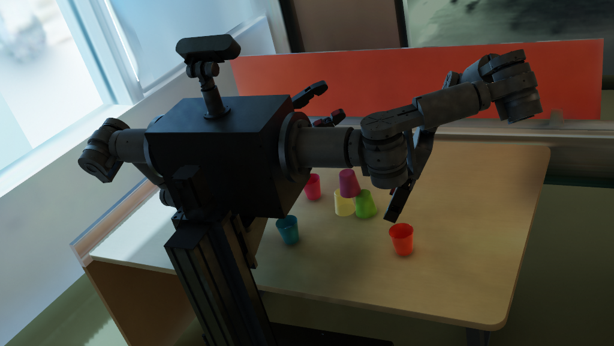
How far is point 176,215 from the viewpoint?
4.188ft

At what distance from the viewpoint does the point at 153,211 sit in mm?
2258

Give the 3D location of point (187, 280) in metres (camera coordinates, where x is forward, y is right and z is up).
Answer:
(1.268, -0.279, -0.251)

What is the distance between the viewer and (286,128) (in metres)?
1.213

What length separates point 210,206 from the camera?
4.098 ft

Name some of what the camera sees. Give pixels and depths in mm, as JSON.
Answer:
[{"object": "red-orange plastic cup", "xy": [405, 239], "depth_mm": 1663}, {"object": "green plastic cup", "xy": [366, 209], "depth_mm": 1897}, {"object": "purple plastic cup", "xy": [346, 190], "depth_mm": 1878}, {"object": "teal plastic cup", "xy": [289, 221], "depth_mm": 1899}]

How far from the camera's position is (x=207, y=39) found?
1251mm

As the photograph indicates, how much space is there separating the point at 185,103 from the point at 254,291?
0.512 metres

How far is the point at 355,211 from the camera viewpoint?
6.360 ft

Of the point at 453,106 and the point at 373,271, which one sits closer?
the point at 453,106

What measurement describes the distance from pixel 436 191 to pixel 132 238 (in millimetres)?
1176

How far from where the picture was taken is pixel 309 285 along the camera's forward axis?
169.8cm

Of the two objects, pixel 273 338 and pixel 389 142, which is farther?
pixel 273 338

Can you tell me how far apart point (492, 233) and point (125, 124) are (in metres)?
1.159

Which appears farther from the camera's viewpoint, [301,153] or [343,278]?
[343,278]

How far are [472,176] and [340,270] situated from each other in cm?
63.5

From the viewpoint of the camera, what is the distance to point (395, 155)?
1.152m

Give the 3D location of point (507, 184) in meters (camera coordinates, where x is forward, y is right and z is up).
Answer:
(1.898, 0.700, -0.041)
